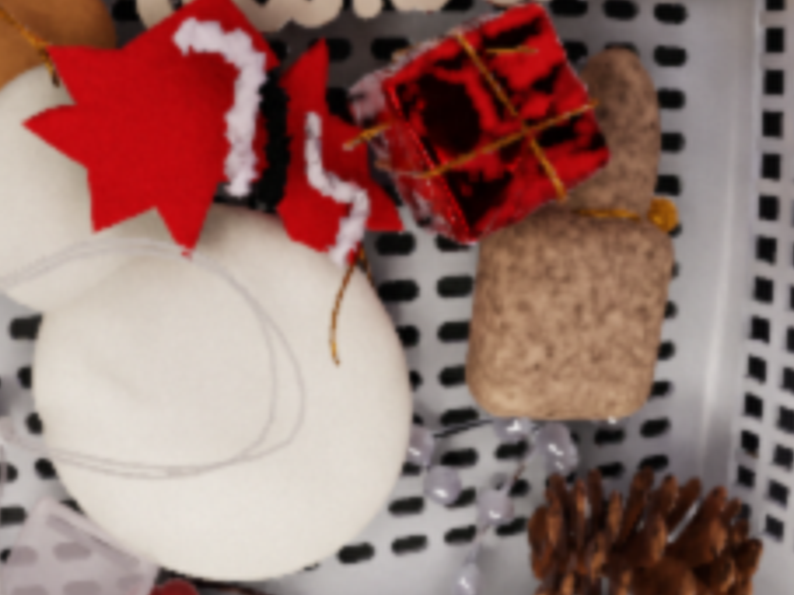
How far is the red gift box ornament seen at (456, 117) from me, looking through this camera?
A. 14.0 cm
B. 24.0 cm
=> A.
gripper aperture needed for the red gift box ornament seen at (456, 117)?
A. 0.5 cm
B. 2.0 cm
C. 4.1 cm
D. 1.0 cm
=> C.
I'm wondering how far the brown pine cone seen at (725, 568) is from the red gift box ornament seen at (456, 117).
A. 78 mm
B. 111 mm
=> B.
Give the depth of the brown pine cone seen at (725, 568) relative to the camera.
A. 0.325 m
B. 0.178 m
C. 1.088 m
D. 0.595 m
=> B.
